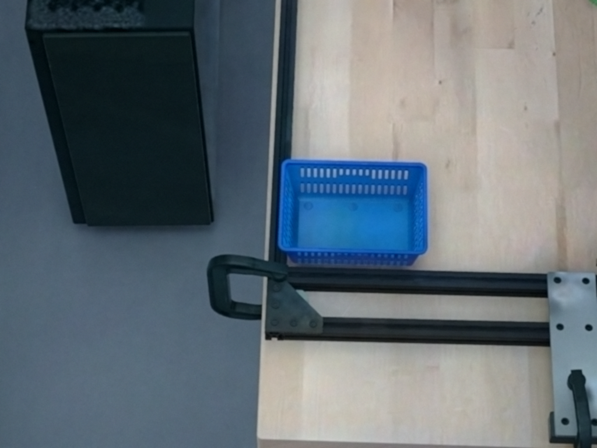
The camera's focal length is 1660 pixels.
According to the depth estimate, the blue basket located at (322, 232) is one hundred eighty centimetres from the camera.
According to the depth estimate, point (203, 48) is two hundred fifty centimetres from the camera.
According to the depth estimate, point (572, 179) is one hundred eighty-four centimetres from the camera.
